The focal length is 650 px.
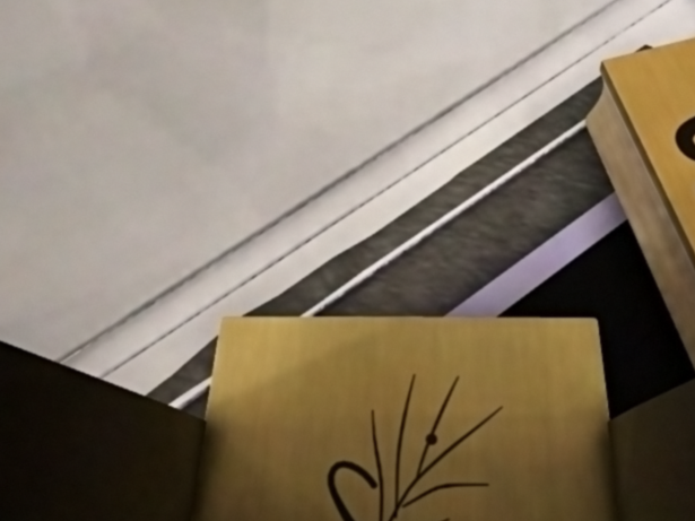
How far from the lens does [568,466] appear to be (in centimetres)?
7.4

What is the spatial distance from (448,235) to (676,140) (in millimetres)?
47

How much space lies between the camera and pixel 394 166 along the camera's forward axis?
13.2cm

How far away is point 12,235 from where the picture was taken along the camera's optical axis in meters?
0.112

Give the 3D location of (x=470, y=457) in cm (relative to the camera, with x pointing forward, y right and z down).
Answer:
(7.6, 1.5, 2.4)

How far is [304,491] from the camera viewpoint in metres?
0.077

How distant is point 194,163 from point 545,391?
72 mm

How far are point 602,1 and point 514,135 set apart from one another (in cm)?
3.5

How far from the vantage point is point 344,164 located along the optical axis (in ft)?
0.416

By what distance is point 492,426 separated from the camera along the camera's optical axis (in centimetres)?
7.8

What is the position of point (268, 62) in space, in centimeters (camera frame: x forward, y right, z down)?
(11.6, -1.3, -3.5)

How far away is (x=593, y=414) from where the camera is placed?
0.077 metres

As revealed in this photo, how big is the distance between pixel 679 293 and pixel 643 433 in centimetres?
4.5

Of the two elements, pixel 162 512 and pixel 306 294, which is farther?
pixel 306 294

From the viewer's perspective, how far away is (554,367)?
0.080 m

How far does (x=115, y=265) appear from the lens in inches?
4.69

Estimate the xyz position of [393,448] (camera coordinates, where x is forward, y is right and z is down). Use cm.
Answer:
(7.8, 0.6, 2.3)

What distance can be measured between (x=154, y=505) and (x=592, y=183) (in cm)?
10.0

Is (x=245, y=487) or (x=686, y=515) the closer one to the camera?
(x=686, y=515)

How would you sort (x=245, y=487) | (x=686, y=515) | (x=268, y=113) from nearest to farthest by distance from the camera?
(x=686, y=515) < (x=245, y=487) < (x=268, y=113)

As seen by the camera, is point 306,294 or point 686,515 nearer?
point 686,515

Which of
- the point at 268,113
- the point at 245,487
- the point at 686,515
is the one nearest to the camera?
the point at 686,515
